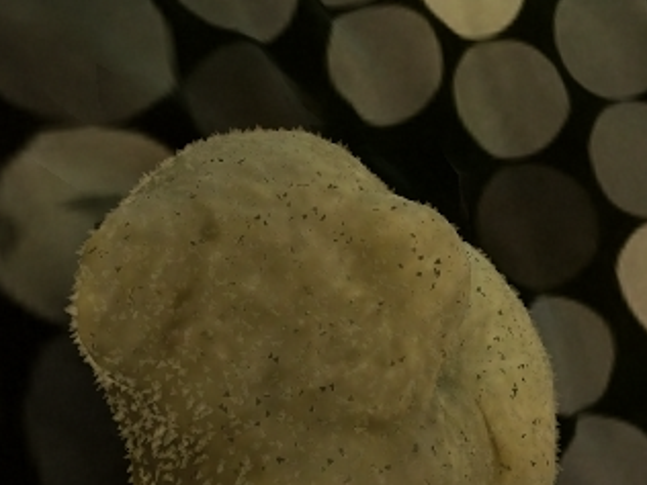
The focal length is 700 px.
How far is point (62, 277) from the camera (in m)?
0.161
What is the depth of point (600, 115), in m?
0.241
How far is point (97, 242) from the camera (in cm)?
11.3
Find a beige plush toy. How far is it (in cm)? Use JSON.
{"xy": [285, 299], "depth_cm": 11.7}
